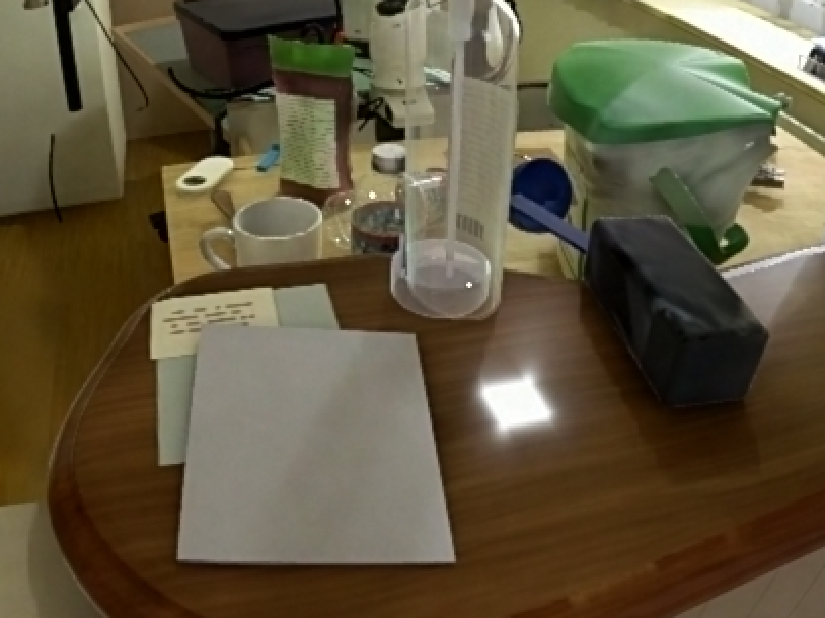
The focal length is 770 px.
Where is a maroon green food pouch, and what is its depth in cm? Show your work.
Pixel: (303, 116)
Edges: (277, 122), (356, 118)
Apparent size = √((356 − 277)² + (122 − 118)²) = 79 px
Physical size ≈ 9.5 cm
Distance = focal length × physical size / apparent size = 770 × 9.5 / 79 = 92.6 cm
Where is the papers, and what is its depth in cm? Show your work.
Pixel: (363, 454)
Edges: (188, 442), (435, 450)
Apparent size = √((435 − 188)² + (450 − 442)²) = 247 px
Physical size ≈ 12.5 cm
Distance = focal length × physical size / apparent size = 770 × 12.5 / 247 = 39.0 cm
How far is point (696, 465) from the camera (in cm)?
37.9
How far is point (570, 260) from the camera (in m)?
0.768
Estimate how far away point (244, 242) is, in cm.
67.7
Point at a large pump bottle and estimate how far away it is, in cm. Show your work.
Pixel: (465, 152)
Edges: (405, 145), (514, 151)
Apparent size = √((514 − 405)² + (151 − 145)²) = 109 px
Physical size ≈ 6.3 cm
Distance = focal length × physical size / apparent size = 770 × 6.3 / 109 = 44.5 cm
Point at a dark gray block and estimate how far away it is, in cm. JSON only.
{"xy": [661, 319], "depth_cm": 40.5}
